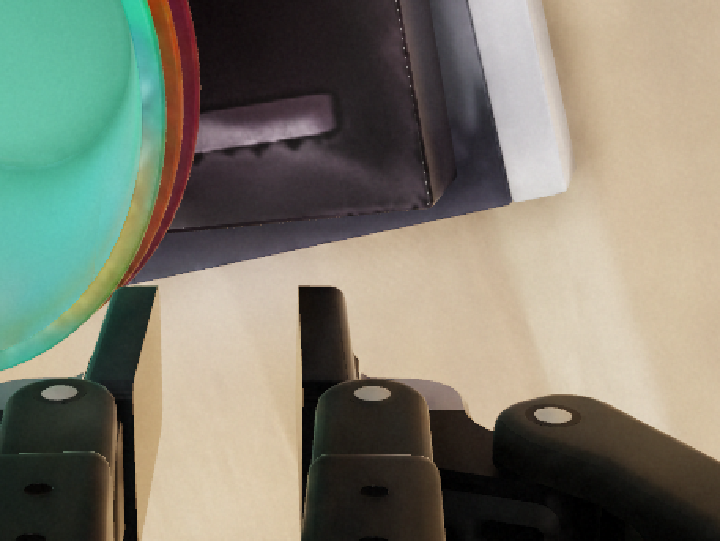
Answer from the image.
**Question:** The spot at (613, 335) — depth, in centimeters? No need to be exact. Return JSON.
**Answer:** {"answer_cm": 37}

**Question:** Which sits in front relative to the camera, the spot at (500, 103) or the spot at (57, 434)? Return JSON.
**Answer:** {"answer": "spot at (57, 434)"}

**Question:** is the spot at (374, 21) behind the spot at (640, 369) depth-wise
Return JSON.
**Answer:** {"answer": false}

**Question:** distance from camera to the spot at (421, 264), in centimeters? No need to be exact. Return JSON.
**Answer:** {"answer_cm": 38}

**Question:** Camera-to-spot at (8, 76) range, in centimeters? No need to be exact. Return JSON.
**Answer:** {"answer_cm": 32}

